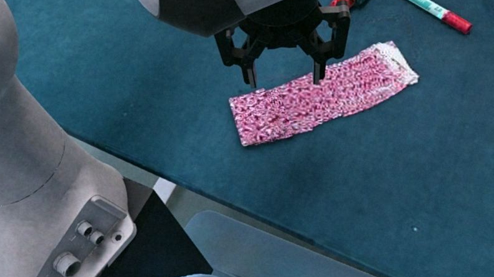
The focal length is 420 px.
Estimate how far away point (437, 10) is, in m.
0.666
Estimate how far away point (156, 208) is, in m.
0.604
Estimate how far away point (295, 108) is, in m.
0.615
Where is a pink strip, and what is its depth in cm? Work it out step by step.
Position in the image: (311, 105)
Edge pixels: (286, 113), (321, 91)
Size in pixels = sqrt((321 - 286)**2 + (113 - 91)**2) = 41 px
Real size ~ 6.4 cm
Depth = focal length * real size / size in pixels = 420 * 6.4 / 41 = 65.6 cm
